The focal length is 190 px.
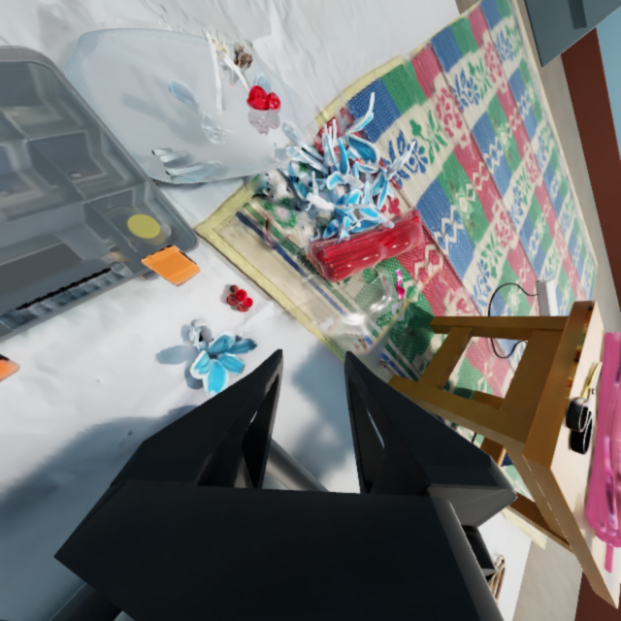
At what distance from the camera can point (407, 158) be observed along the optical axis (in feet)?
1.24

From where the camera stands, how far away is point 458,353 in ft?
1.34

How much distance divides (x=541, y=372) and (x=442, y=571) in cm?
43.6

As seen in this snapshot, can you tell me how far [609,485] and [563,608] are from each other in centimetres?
155.9

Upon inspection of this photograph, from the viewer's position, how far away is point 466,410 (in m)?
0.31

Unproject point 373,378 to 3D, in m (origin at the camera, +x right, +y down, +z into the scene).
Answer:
(0.027, 0.029, 0.078)

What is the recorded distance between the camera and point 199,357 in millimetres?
250

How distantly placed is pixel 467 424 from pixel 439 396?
0.05 metres

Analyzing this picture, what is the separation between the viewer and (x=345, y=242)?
1.217 ft

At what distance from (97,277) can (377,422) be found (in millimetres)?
302

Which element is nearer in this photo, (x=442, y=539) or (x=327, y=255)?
(x=442, y=539)

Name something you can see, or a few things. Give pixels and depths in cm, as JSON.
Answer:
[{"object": "clear plastic sleeve", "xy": [360, 302], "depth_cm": 40.2}, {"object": "blue flower", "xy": [214, 368], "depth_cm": 27.2}]

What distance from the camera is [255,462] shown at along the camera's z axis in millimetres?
82

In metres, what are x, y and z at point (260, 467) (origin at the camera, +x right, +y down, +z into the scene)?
(-0.022, 0.068, 0.081)

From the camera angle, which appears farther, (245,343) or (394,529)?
(245,343)

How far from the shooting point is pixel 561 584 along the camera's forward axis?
34.39 inches

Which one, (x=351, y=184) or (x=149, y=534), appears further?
(x=351, y=184)

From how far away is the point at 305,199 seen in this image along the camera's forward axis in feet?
1.13
